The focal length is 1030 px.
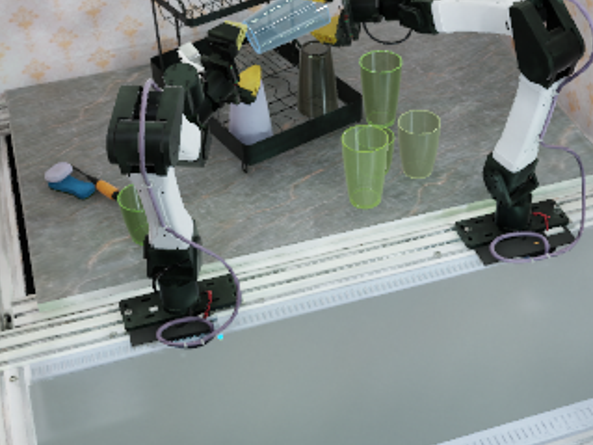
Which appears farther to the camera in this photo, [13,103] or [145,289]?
[13,103]

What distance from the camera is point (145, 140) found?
143.2cm

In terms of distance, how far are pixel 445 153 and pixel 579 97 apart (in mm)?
361

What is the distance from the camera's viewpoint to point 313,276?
179.1 centimetres

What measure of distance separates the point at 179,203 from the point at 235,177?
0.42m

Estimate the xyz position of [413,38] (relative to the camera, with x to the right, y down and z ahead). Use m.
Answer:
(0.269, -0.423, 2.372)

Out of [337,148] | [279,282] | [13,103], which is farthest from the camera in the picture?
[13,103]

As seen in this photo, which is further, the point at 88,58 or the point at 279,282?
the point at 88,58

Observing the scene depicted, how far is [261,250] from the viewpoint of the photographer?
1.83m

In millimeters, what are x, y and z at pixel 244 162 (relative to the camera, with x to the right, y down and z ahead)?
(-99, -114, 1987)

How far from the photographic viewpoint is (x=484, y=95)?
2177 millimetres

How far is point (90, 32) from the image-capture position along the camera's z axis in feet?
7.40

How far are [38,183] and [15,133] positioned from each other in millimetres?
190

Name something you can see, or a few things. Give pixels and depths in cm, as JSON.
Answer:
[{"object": "green clear cup", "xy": [363, 174], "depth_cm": 184.3}, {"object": "black wire dish rack", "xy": [158, 62], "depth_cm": 223.3}, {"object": "blue clear cup", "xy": [261, 25], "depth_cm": 181.0}]

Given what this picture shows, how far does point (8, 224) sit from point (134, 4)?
565 millimetres

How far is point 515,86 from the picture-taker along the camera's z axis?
2.20 m

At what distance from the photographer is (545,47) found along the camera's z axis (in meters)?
1.54

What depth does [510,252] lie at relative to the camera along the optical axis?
5.881 feet
